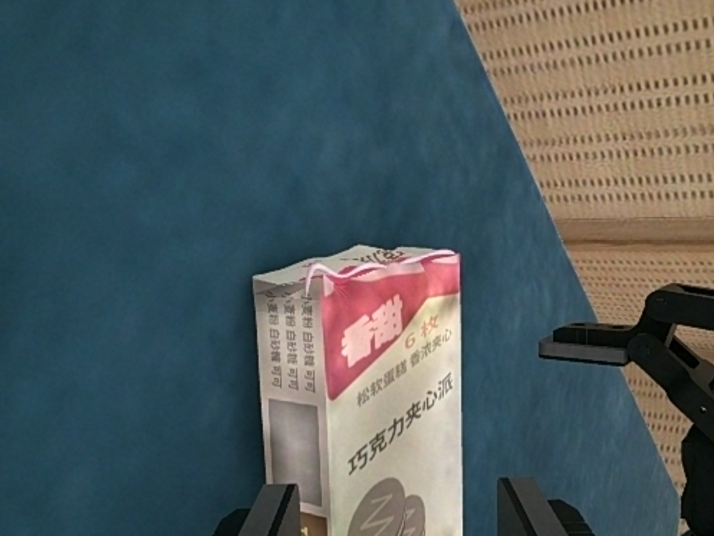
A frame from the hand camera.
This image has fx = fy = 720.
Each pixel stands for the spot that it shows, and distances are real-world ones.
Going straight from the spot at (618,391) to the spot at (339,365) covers 47.5 centimeters.
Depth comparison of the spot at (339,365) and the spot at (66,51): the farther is the spot at (339,365).
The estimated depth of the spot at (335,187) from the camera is 32.1 centimeters.
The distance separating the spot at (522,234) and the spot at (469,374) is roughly 11.2 centimeters.
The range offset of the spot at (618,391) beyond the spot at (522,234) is 18.5 centimeters.
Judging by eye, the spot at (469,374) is 42.6 centimeters from the camera.
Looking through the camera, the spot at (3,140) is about 20.4 centimeters away.
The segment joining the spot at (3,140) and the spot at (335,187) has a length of 14.6 centimeters.
